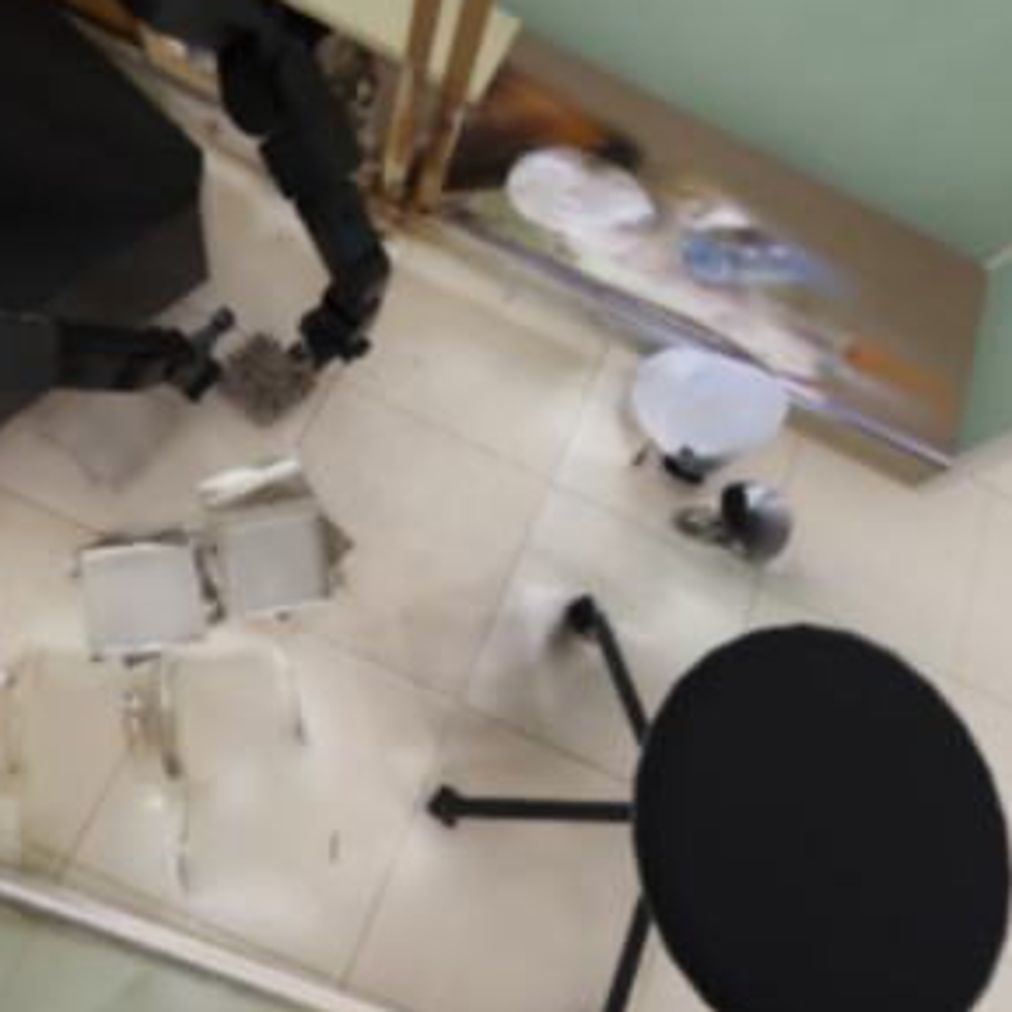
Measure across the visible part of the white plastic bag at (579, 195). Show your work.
True size ≈ 26.3 cm
Edges: (512, 168), (651, 225)
Apparent size = sqrt((651 - 512)^2 + (225 - 168)^2) = 150 px
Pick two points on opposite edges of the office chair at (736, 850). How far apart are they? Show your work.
True size ≈ 57.3 cm
Edges: (523, 798), (1011, 918)
Apparent size = sqrt((1011 - 523)^2 + (918 - 798)^2) = 503 px
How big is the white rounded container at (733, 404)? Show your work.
True size ≈ 19.4 cm
Edges: (658, 447), (741, 364)
Apparent size = sqrt((741 - 658)^2 + (447 - 364)^2) = 117 px
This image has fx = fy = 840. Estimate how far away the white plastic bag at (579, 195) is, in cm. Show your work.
Depth = focal length * true size / apparent size = 840 * 26.3 / 150 = 147.3 cm
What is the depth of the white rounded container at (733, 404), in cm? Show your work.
Depth = focal length * true size / apparent size = 840 * 19.4 / 117 = 139.3 cm
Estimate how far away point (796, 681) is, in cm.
87.8
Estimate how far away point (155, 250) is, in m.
1.202
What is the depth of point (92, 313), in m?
1.200
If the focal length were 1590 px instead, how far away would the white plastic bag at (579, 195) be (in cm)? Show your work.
Depth = focal length * true size / apparent size = 1590 * 26.3 / 150 = 278.8 cm
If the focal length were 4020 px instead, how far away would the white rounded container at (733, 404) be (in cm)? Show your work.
Depth = focal length * true size / apparent size = 4020 * 19.4 / 117 = 666.6 cm
